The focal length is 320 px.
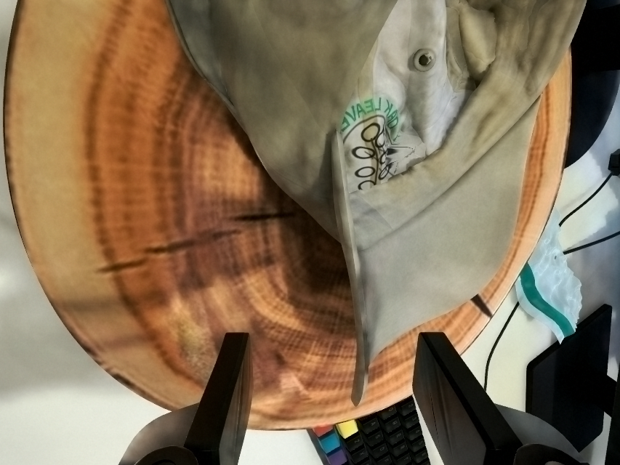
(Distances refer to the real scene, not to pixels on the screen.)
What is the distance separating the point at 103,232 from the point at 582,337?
637 millimetres

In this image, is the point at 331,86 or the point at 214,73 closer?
the point at 331,86

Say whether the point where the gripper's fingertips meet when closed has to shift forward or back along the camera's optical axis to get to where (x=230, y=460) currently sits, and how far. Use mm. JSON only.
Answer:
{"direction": "back", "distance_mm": 32}

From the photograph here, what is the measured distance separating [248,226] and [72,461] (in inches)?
8.09

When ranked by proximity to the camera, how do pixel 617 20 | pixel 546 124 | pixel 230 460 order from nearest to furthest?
pixel 230 460 → pixel 546 124 → pixel 617 20

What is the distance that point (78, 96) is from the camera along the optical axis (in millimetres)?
111

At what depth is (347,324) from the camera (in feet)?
0.630

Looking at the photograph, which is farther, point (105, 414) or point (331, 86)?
point (105, 414)

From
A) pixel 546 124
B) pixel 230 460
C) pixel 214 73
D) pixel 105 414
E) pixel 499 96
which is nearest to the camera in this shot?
pixel 230 460

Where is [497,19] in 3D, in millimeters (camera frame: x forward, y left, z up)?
(166, -96, 109)

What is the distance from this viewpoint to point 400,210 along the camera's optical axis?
169 millimetres

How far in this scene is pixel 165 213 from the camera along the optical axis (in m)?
0.131

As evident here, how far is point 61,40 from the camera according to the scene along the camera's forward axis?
10.6cm

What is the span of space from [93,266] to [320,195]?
0.326ft

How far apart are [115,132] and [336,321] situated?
14.2 centimetres

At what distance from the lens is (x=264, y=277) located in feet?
0.520

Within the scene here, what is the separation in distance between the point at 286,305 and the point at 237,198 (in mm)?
63

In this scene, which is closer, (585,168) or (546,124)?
(546,124)

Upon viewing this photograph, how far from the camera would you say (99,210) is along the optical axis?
122mm

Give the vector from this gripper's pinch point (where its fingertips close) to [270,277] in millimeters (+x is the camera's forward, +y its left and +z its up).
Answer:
(60, 27, 16)

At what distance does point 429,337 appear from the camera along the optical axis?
0.091 meters

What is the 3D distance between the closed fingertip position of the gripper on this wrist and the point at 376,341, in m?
0.084

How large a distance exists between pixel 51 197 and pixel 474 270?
0.212 metres

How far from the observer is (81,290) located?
0.130 meters

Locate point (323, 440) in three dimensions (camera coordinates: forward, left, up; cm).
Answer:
(27.2, -1.1, -17.6)

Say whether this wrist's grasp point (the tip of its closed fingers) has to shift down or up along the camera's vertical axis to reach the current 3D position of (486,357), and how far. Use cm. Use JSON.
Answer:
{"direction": "down", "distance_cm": 11.7}

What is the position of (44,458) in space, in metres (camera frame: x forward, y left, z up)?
(0.198, 0.166, -0.141)
